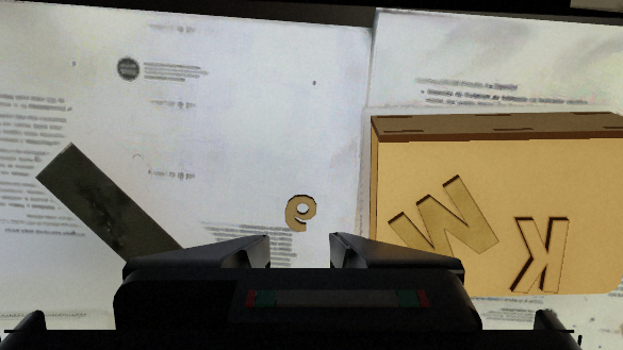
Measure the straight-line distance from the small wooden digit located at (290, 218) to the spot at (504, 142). 0.093m
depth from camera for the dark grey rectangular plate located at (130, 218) 0.231m
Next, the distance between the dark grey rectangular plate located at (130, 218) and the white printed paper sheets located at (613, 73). 0.212m
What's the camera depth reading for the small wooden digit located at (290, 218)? 0.229m
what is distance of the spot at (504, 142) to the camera 0.193m
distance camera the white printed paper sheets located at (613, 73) 0.213m
